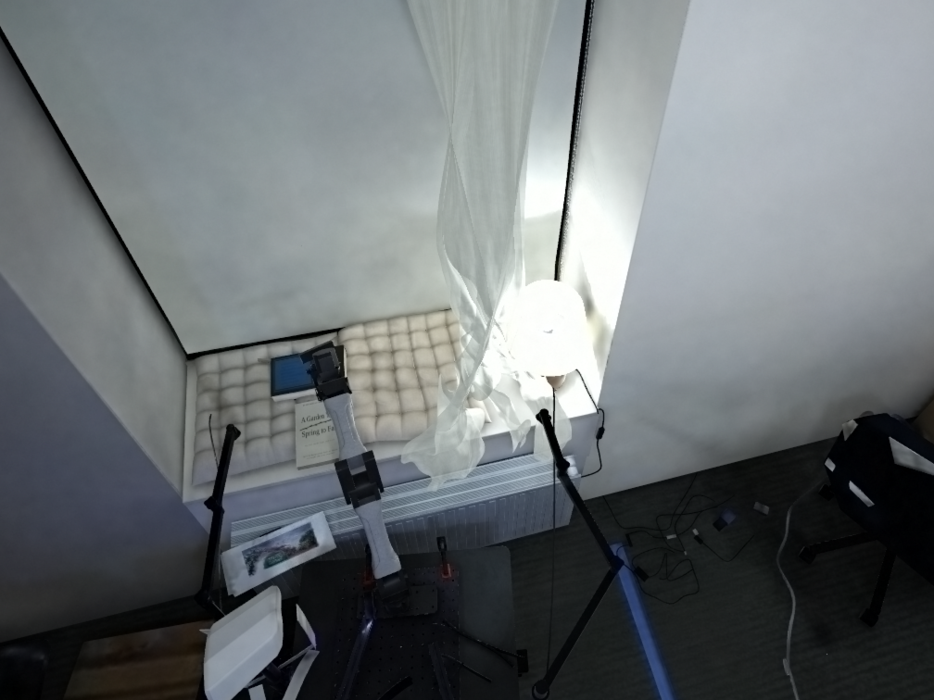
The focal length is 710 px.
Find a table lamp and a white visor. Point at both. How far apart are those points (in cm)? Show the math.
Table lamp: pixel (528, 344), depth ≈ 204.7 cm
White visor: pixel (250, 647), depth ≈ 140.5 cm
Offset across the image ≈ 76.8 cm
Depth offset = 204.7 − 140.5 = 64.2 cm
Total distance = √(offset across the image² + depth offset²) = √(76.8² + 64.2²) = 100.1 cm
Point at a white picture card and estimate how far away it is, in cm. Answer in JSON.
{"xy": [300, 541], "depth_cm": 212.8}
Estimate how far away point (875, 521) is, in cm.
241.7
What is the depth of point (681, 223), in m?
1.671
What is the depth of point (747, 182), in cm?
162.5
